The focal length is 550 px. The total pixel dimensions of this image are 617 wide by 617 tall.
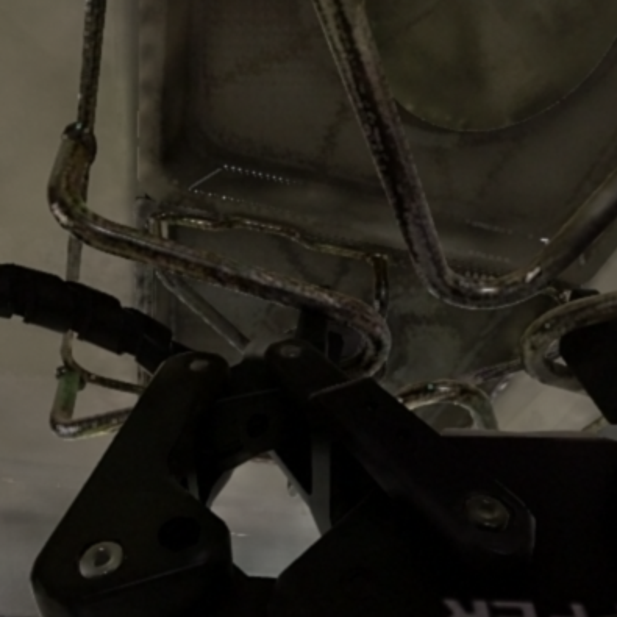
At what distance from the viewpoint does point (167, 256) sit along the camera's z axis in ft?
0.41

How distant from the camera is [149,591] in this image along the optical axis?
68 mm

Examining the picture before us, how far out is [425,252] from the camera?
4.72 inches

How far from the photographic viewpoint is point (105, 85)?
213 mm

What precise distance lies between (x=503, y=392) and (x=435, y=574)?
30.0cm

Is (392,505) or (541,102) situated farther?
(541,102)

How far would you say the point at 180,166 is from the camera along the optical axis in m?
0.25

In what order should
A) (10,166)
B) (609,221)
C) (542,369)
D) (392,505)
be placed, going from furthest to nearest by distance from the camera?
(10,166), (542,369), (609,221), (392,505)

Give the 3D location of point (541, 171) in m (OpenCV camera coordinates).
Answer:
(0.110, -0.065, 0.256)

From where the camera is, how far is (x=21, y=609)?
38.8 centimetres

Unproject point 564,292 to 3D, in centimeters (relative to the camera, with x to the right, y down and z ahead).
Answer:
(13.1, -0.8, 27.5)

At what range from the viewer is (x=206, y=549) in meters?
0.07

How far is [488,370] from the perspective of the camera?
0.28m

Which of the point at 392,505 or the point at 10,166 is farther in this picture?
the point at 10,166

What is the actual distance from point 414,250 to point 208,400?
0.177ft

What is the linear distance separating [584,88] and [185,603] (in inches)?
9.48

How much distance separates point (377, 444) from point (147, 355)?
0.07 metres
